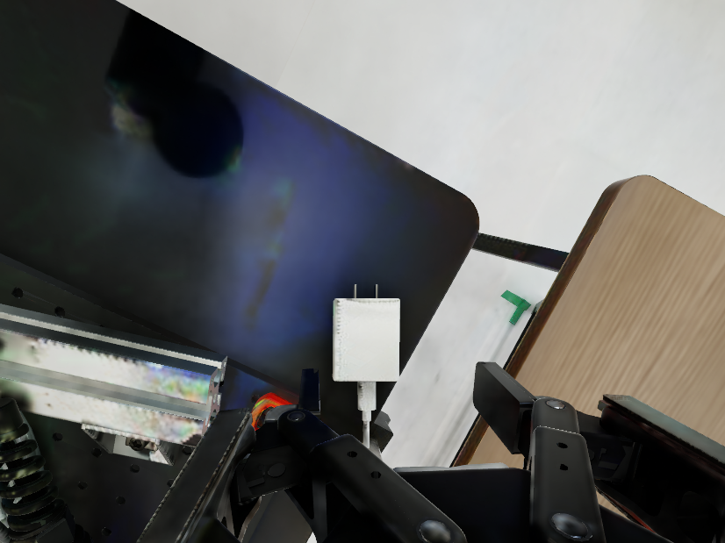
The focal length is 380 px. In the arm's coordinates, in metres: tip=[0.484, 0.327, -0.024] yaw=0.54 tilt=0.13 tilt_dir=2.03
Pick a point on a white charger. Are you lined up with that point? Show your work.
White charger: at (371, 338)
Going straight down, the gripper lands at: (377, 354)
Gap right in the picture ≈ -0.003 m
Gap up in the picture ≈ 0.009 m
Picture right, in the arm's axes = (cos(yaw), sin(yaw)) = (cos(0.54), sin(0.54)) = (0.858, 0.514)
Picture up, in the arm's axes = (-sin(yaw), cos(yaw)) = (-0.514, 0.858)
Move = gap right × picture right + gap up × picture up = -0.003 × (0.858, 0.514) + 0.009 × (-0.514, 0.858) = (-0.007, 0.006) m
Target = tip + move = (0.484, 0.327) + (-0.007, 0.006) = (0.477, 0.333) m
Length of the move = √((-0.007)² + 0.006²) = 0.009 m
Lined up (within 0.02 m)? 0.009 < 0.02, so yes
